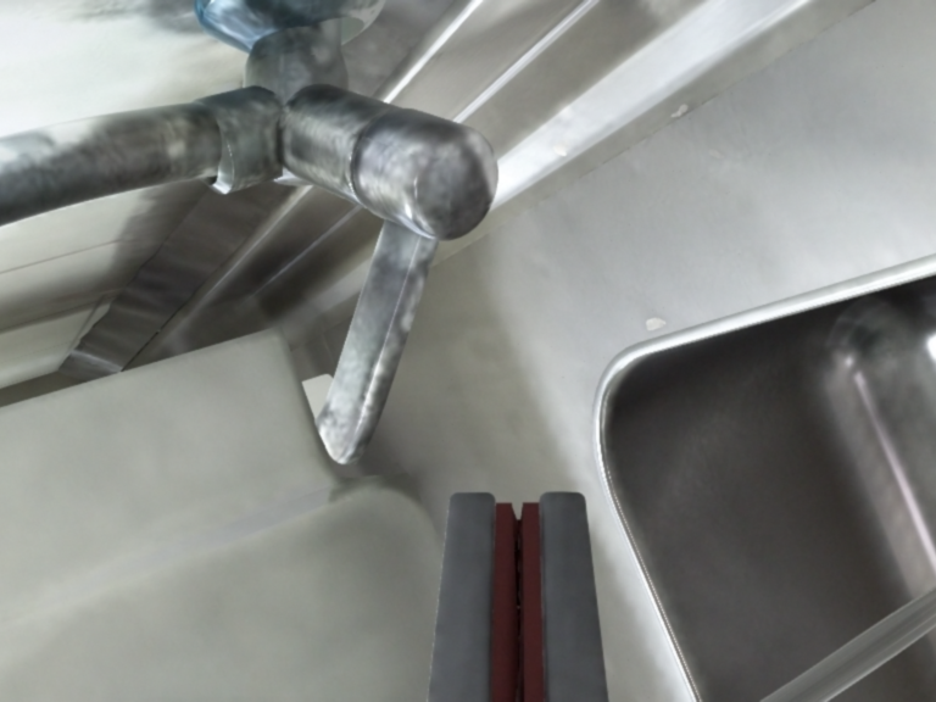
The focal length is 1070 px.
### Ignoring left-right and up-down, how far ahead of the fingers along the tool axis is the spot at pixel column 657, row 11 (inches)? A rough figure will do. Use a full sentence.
The forward offset of the spot at pixel column 657, row 11 from the gripper's fingertips along the gripper's axis is 7 in.

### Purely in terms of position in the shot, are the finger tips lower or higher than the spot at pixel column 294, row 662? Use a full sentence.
In the shot, the finger tips appear higher than the spot at pixel column 294, row 662.

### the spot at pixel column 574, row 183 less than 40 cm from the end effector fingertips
yes

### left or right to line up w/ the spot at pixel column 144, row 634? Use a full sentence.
With respect to the fingers, the spot at pixel column 144, row 634 is located on the left.

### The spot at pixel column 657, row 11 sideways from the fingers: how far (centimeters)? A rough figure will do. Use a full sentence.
The horizontal offset in the image from the tool tip to the spot at pixel column 657, row 11 is 4 cm right.

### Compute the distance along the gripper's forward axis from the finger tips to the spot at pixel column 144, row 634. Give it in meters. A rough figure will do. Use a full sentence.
Depth-wise, along the approach, the spot at pixel column 144, row 634 lies in front of the fingers by 0.21 m.

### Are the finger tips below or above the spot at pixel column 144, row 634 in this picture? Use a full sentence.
In the picture, the finger tips are above the spot at pixel column 144, row 634.

